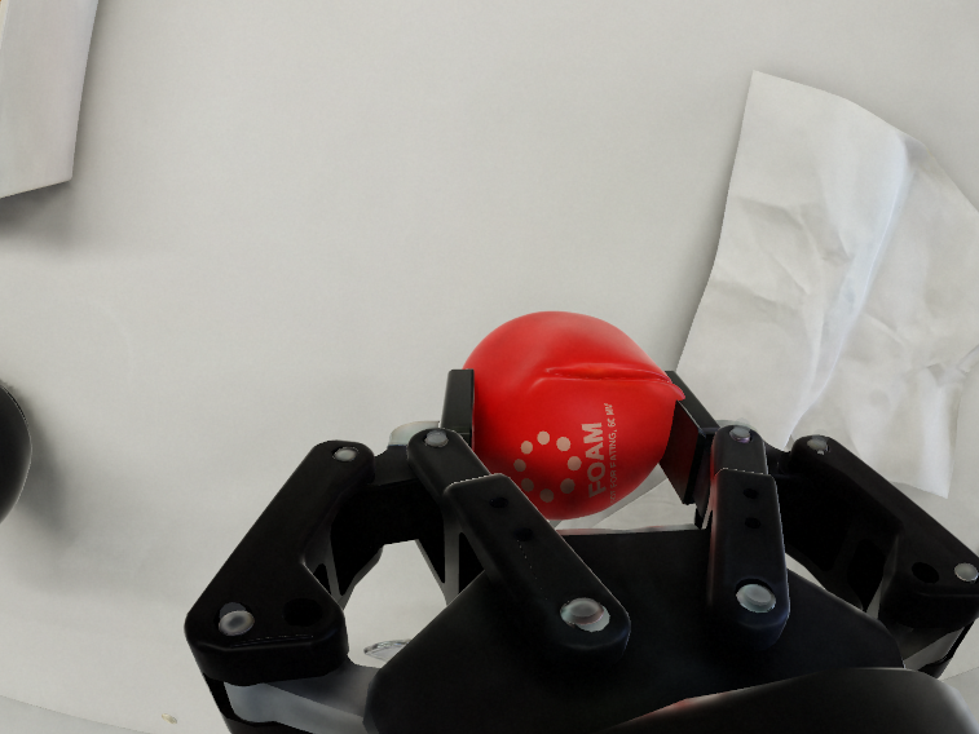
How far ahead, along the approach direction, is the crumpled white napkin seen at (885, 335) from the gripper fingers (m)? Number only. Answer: 0.084
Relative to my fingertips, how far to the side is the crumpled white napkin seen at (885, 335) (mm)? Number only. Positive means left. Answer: -188
